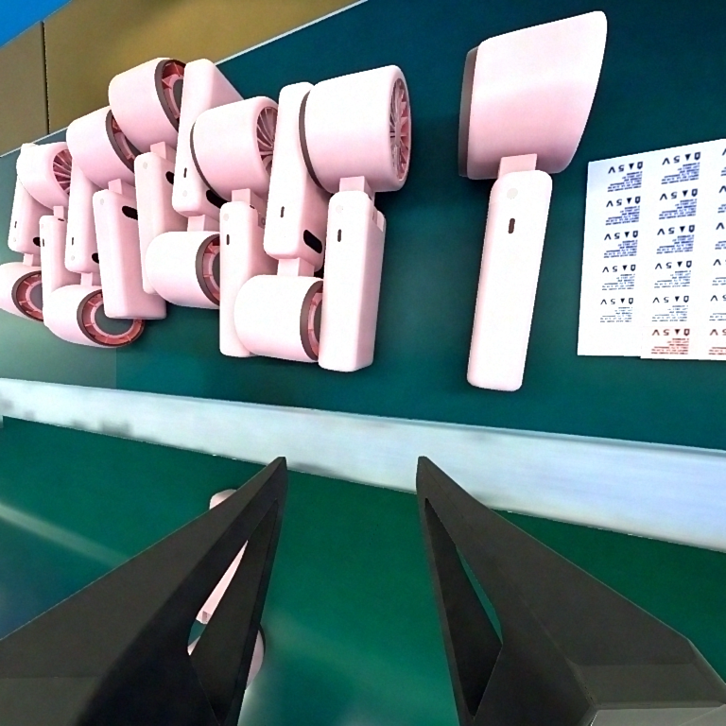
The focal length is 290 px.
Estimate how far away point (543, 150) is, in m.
0.14
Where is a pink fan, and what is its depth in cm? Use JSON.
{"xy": [543, 92], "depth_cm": 12.9}
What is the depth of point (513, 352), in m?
0.15
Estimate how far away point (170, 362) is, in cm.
30.0
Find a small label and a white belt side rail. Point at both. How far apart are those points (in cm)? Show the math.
Small label: pixel (676, 339), depth: about 15.9 cm
White belt side rail: pixel (341, 446), depth: about 23.5 cm
Offset in the image plane: about 20.7 cm
Depth offset = 23.5 - 15.9 = 7.6 cm
Straight-line distance = sqrt(offset in the image plane^2 + depth offset^2) = sqrt(20.7^2 + 7.6^2) = 22.1 cm
